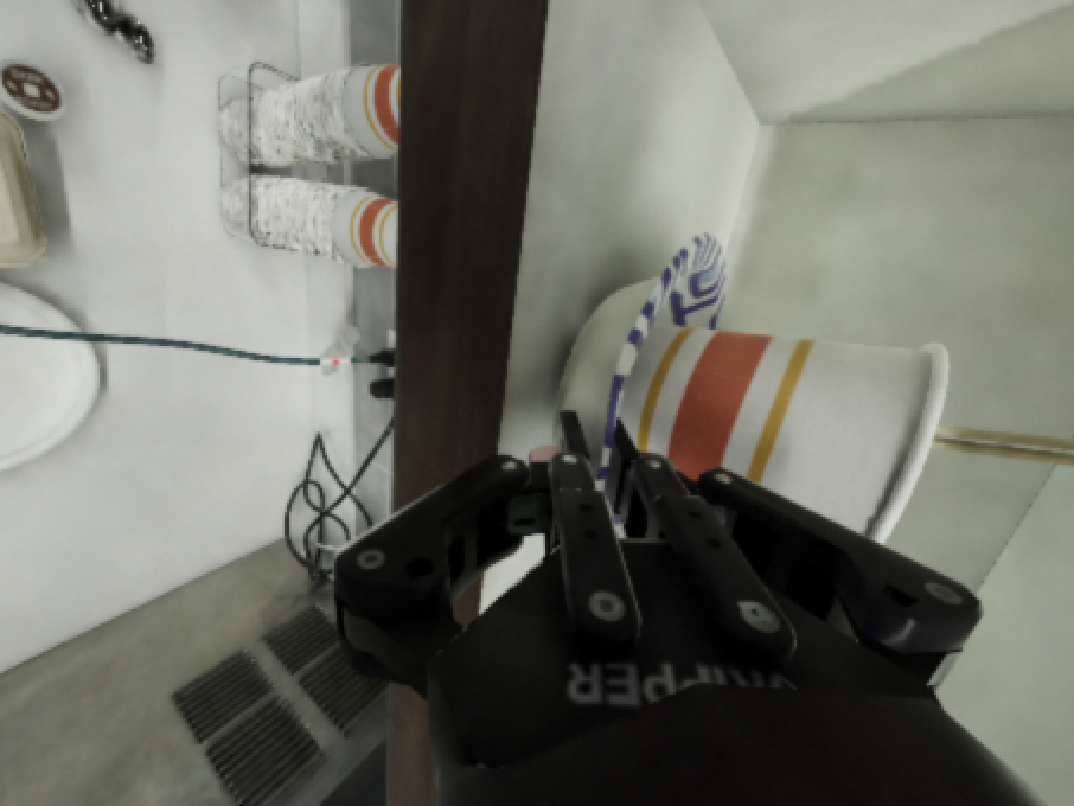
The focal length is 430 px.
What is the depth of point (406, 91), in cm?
14.6
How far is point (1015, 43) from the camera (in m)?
0.19
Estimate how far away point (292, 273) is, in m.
0.73
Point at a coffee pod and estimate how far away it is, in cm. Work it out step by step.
Position in the image: (22, 86)
Edge pixels: (18, 111), (40, 66)
Size in pixels = sqrt((40 - 18)^2 + (111 - 66)^2) = 50 px
Real size ≈ 5.0 cm
Distance from the camera = focal length * real size / size in pixels = 430 * 5.0 / 50 = 43.0 cm
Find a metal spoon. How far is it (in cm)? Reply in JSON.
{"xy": [126, 29], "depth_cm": 49.8}
